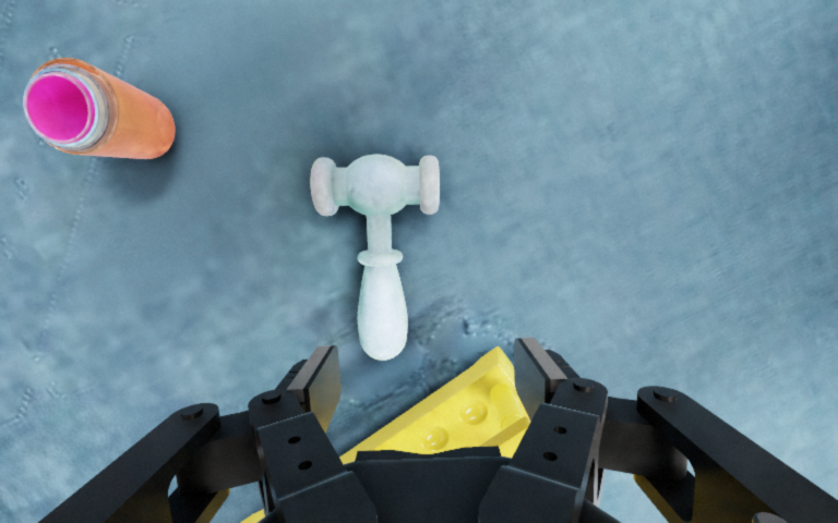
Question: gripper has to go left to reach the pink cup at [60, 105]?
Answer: Yes

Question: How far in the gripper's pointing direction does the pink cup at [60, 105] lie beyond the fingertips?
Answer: The fingertips would draw even with the pink cup at [60, 105] after a forward move of 2.6 inches.

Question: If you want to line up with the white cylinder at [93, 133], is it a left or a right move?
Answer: In the photo, the white cylinder at [93, 133] is found to the left of the gripper.

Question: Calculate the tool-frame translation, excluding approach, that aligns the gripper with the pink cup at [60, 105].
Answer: The in-plane displacement from the gripper axis to the pink cup at [60, 105] amounts to 7.4 inches to the left and 4.4 inches up.

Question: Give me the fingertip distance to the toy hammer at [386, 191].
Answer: From the end effector fingertips to the toy hammer at [386, 191] it is 4.1 inches.

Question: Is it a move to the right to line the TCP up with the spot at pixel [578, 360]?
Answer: Yes

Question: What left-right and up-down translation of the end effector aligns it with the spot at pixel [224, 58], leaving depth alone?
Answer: For the TCP to aim directly at the spot at pixel [224, 58], the required in-plane correction is 4.9 inches to the left and 5.9 inches up.

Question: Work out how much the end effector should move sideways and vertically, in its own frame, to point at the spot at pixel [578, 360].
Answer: In the tool frame, pointing the fingers straight at the spot at pixel [578, 360] calls for a shift of 4.2 inches to the right and 1.8 inches down.

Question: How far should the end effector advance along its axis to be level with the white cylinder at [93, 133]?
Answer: For the fingertips to be even with the white cylinder at [93, 133], the arm must advance 2.0 inches.

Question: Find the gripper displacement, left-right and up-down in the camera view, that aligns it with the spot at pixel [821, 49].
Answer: The lateral and vertical move bringing the gripper in line with the spot at pixel [821, 49] is 9.3 inches to the right and 5.9 inches up.

